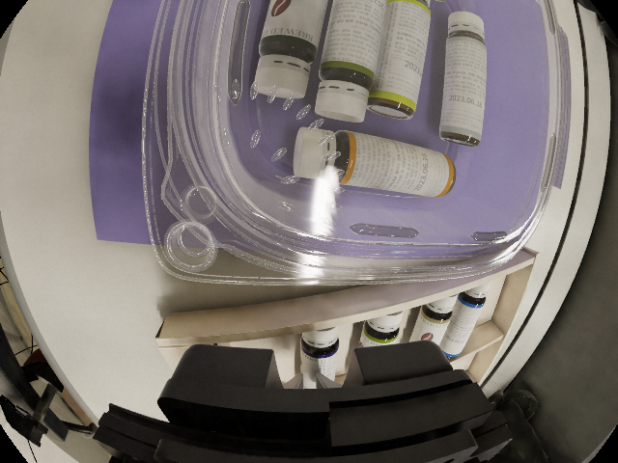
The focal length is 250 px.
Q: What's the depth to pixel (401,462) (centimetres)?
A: It's about 2.2 cm away.
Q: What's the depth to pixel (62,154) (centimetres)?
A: It's about 8.8 cm away.
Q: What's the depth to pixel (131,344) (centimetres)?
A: It's about 13.8 cm away.
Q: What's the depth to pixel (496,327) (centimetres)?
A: It's about 19.2 cm away.
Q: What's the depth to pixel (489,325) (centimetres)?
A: It's about 19.7 cm away.
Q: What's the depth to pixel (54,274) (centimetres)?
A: It's about 10.8 cm away.
